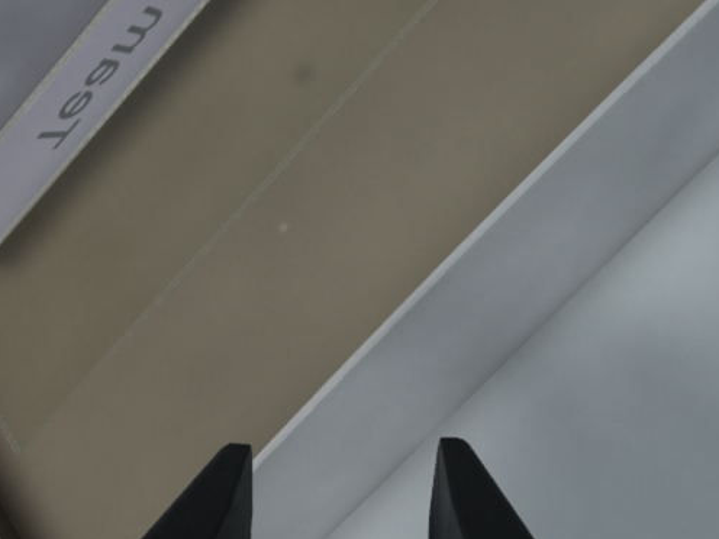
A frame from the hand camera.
Between the point at (428,220) and the name plate at (132,171), which is at greater depth?
[A] the point at (428,220) [B] the name plate at (132,171)
Answer: B
how far between the point at (428,220) and the name plate at (132,171)
[A] 19.0 cm [B] 8.7 cm
Answer: B
distance from camera to the point at (611,245)?
[A] 43.8 cm [B] 19.9 cm
Answer: B
Work out whether the point at (222,510) or the point at (328,174) is the more distant one.
[A] the point at (222,510) [B] the point at (328,174)
Answer: B
For this image, determine the depth of the point at (242,270).
[A] 24.4 cm [B] 48.2 cm [C] 34.3 cm [D] 67.8 cm
Answer: A
How far into the scene is the point at (452,384), counting from the camera?
[A] 20.2 cm [B] 56.0 cm [C] 28.4 cm [D] 39.8 cm
Answer: A
How far into the scene is the point at (60,446), counting from the camera?
[A] 25.9 cm [B] 43.6 cm [C] 123.6 cm [D] 73.4 cm
Answer: A
